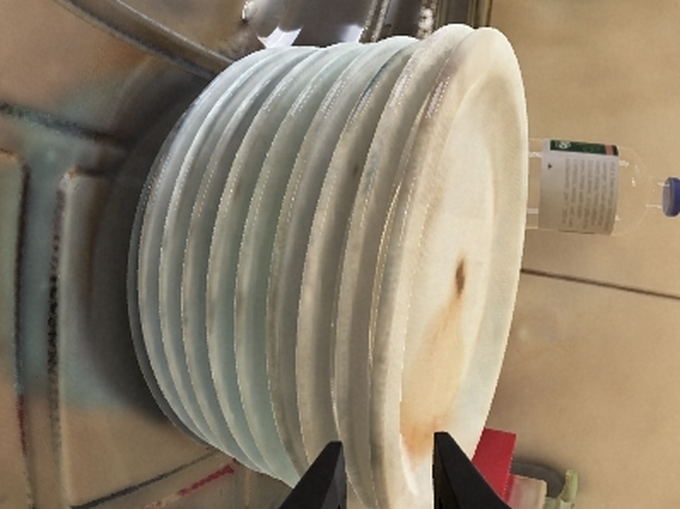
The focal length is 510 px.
Prompt: Which side would I find the clear bottle at column 576, row 183 on relative to my fingers, left or right? Answer in JSON.
Response: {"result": "right"}

Prompt: how far ahead of the gripper tips is the clear bottle at column 576, row 183 along its axis
In cm, please. Answer in JSON.
Response: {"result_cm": 21.3}

Prompt: Robot, how far forward along the approach axis is pixel column 311, row 181 from your fingertips? In cm, please. Answer in JSON.
Response: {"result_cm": 4.9}

Prompt: How far laterally do the gripper fingers have to travel to be aligned with pixel column 311, row 181? In cm, please. Answer in JSON. Use signs: + is right.
Response: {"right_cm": -2.0}

